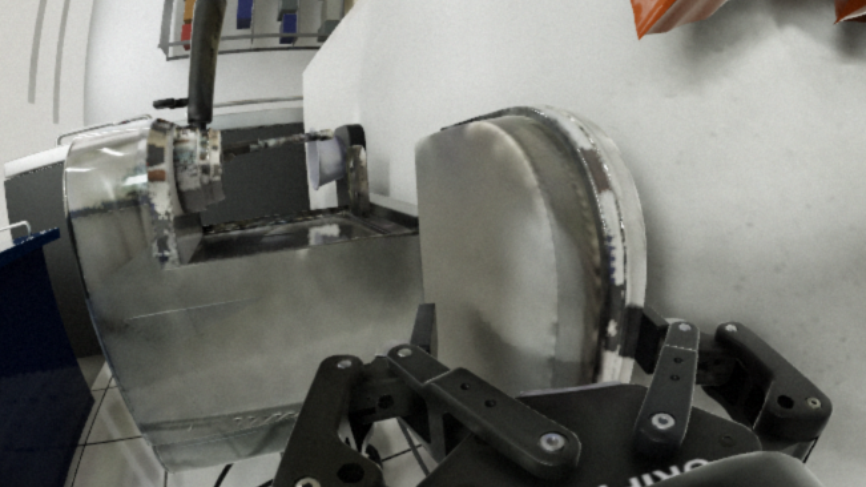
Input: Please say if the espresso machine located at (351, 273) is on the left or right of the tool.
1: right
2: left
Output: 2: left
Input: What is the forward (approach-axis) distance from the jaw tips to the espresso machine located at (351, 273)?
1: 15 cm
2: 10 cm
Output: 2: 10 cm
